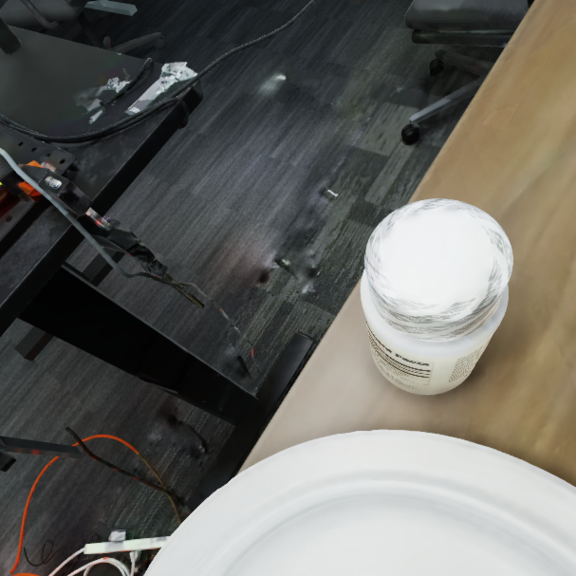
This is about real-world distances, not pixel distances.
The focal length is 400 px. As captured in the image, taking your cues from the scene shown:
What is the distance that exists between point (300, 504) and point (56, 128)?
483 mm

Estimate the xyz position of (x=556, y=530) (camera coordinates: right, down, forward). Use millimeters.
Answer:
(86, 78, 129)

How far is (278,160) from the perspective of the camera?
1732 mm

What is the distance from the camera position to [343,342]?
0.638 ft

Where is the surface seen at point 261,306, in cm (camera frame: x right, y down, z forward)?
(-9.4, 6.4, 143.4)

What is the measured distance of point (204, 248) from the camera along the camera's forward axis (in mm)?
1614

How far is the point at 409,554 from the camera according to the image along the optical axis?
0.493 ft

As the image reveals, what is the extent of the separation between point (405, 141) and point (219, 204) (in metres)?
0.787

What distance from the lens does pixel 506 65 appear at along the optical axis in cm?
24.9

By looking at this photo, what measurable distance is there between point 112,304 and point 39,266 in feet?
0.935

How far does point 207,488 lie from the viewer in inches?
45.57

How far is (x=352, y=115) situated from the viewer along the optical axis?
5.736 feet

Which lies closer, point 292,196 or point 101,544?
point 101,544

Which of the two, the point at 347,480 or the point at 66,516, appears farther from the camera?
the point at 66,516

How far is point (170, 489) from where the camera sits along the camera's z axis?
4.016ft

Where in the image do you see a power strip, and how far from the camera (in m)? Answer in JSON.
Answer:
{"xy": [125, 541], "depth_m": 1.140}

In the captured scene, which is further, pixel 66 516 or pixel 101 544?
pixel 66 516

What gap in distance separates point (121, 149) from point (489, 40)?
3.733 feet
